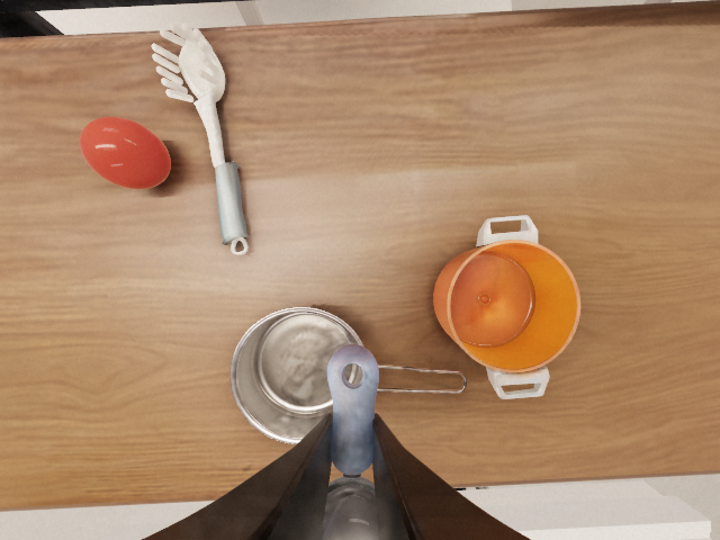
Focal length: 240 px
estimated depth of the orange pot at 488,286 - 18.5 centimetres
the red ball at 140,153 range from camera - 15.5 centimetres
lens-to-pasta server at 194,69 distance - 18.2 centimetres
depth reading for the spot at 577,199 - 18.9 centimetres
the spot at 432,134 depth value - 18.9 centimetres
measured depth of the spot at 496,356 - 16.9 centimetres
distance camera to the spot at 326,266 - 19.0 centimetres
